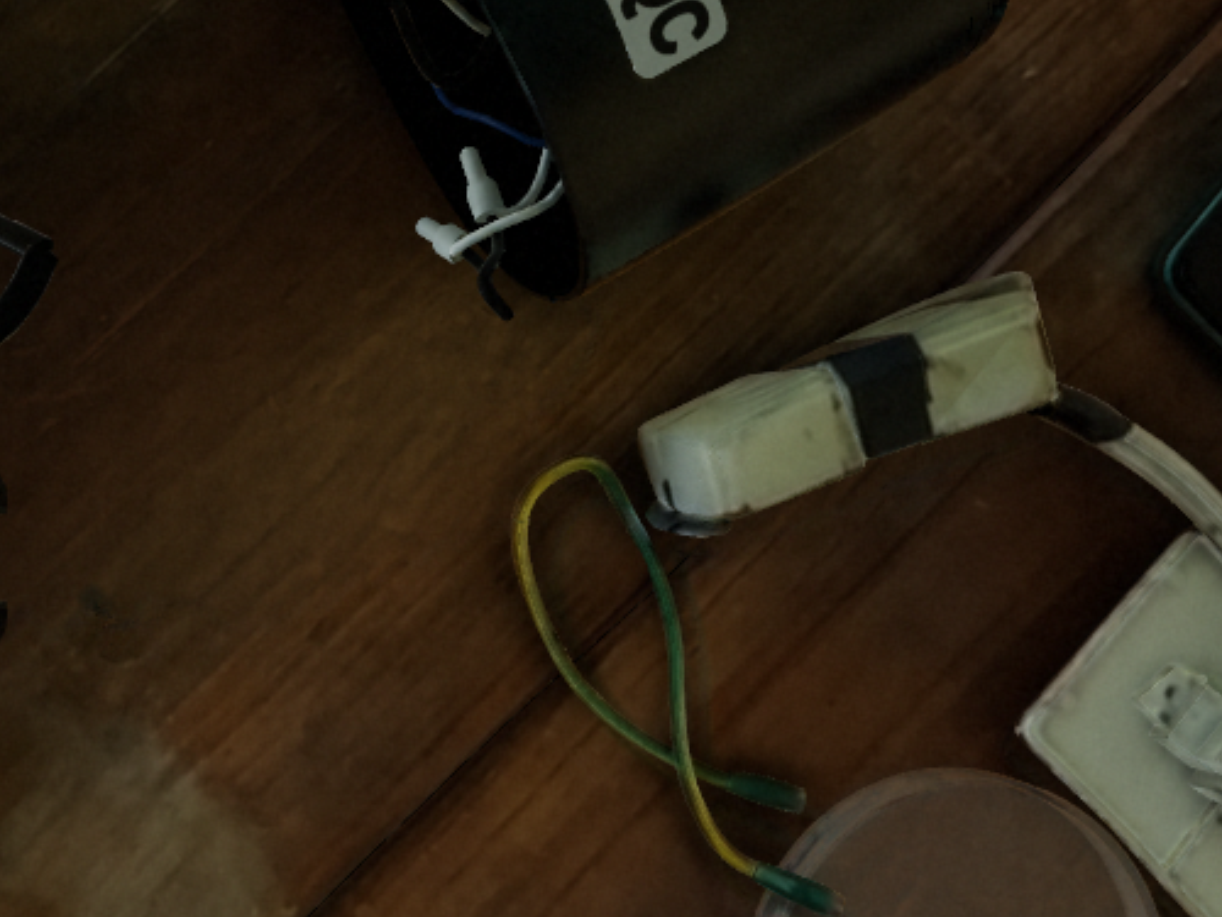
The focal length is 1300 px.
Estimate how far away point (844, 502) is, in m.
0.35
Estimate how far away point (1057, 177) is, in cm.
35.6
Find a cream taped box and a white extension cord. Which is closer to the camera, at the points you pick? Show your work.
Cream taped box: at (922, 350), depth ≈ 29.6 cm
White extension cord: at (1184, 478), depth ≈ 33.7 cm
Compare the depths: 29.6 < 33.7
Closer: cream taped box
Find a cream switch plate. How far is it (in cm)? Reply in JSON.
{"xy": [1189, 756], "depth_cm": 34.3}
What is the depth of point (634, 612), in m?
0.34
